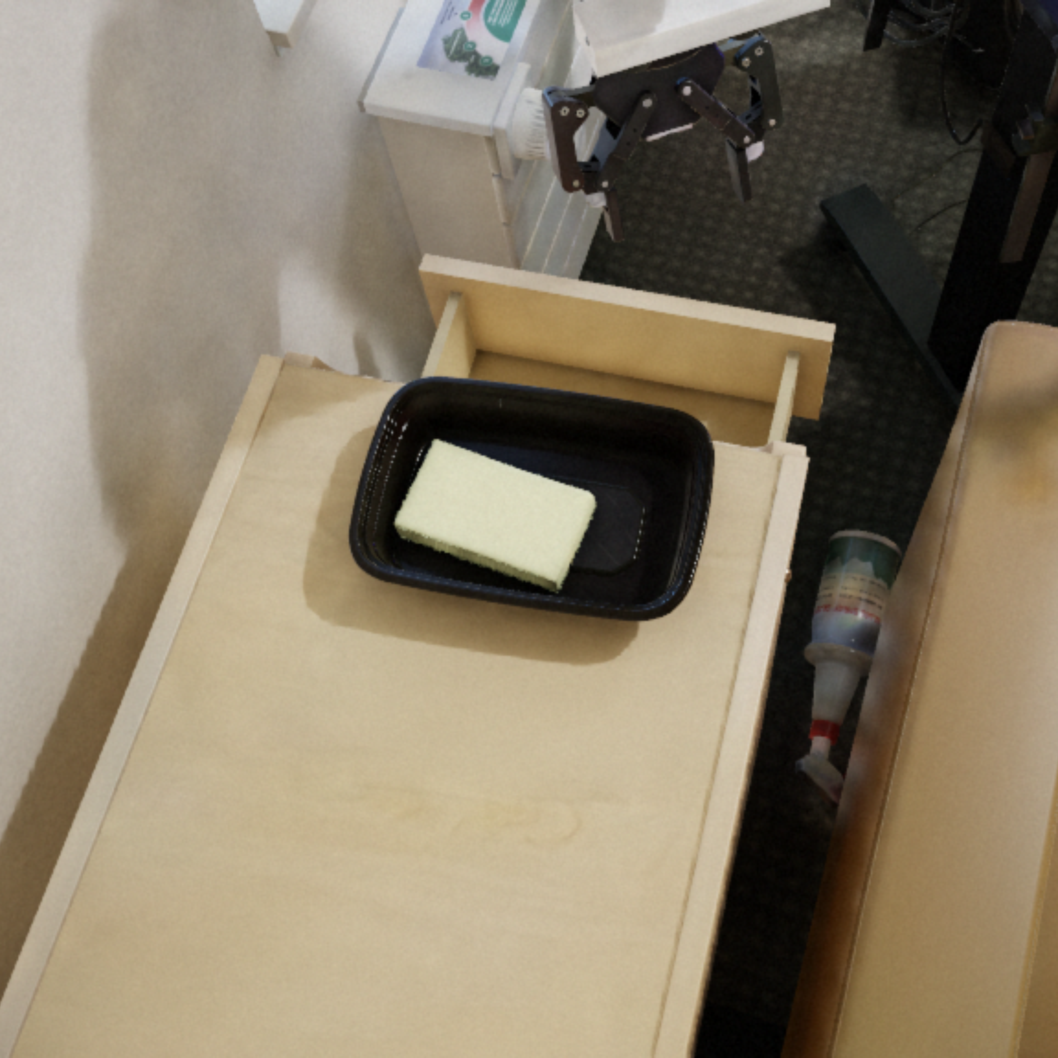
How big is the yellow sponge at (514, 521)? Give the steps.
Actual size ≈ 11.8 cm
Opposite edges: (411, 486), (580, 545)
Size in pixels = √((580 − 411)² + (545 − 486)²) = 179 px
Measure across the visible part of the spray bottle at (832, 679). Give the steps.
Actual size ≈ 30.3 cm
Opposite edges: (806, 783), (869, 532)
Size in pixels = √((869 − 806)² + (783 − 532)²) = 259 px
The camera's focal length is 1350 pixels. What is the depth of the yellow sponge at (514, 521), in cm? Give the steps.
Distance from the camera = focal length × actual size ÷ size in pixels = 1350 × 11.8 ÷ 179 = 89.0 cm
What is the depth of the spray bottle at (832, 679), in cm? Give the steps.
Distance from the camera = focal length × actual size ÷ size in pixels = 1350 × 30.3 ÷ 259 = 157.9 cm
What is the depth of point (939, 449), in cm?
170.9
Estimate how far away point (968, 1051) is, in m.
0.78
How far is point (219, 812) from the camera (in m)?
0.83
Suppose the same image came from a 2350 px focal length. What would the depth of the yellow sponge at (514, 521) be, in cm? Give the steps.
Distance from the camera = focal length × actual size ÷ size in pixels = 2350 × 11.8 ÷ 179 = 154.9 cm
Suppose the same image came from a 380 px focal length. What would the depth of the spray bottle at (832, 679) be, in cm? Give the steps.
Distance from the camera = focal length × actual size ÷ size in pixels = 380 × 30.3 ÷ 259 = 44.5 cm
